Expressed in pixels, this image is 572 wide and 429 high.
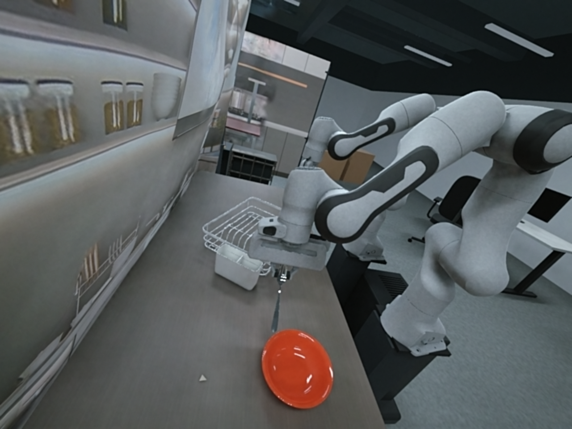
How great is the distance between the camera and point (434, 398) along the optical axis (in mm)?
1381

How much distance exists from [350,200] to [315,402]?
42.9 centimetres

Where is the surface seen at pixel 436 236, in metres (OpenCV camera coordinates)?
(0.447, 0.066, 0.673)

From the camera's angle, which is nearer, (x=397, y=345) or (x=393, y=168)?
(x=393, y=168)

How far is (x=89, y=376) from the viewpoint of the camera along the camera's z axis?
0.456 metres

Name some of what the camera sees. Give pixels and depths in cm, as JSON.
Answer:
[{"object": "orange-red bowl", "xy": [283, 369], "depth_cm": 56.0}, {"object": "white cutlery holder", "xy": [230, 258], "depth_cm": 78.9}, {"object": "silver utensil", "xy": [275, 321], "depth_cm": 55.5}]

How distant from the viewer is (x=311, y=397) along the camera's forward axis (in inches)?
20.02

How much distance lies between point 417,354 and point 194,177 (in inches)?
53.36

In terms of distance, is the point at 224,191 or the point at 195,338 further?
the point at 224,191

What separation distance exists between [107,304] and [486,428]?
2045 mm

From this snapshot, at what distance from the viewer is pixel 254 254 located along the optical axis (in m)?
0.566

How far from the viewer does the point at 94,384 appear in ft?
1.472

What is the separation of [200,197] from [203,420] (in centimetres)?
93.9

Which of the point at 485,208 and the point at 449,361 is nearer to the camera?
the point at 485,208

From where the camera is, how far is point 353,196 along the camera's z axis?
420mm

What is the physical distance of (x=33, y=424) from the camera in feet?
1.257

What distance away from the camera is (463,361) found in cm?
168.7

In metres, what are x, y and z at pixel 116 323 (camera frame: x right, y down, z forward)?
(-0.415, 0.267, 0.554)
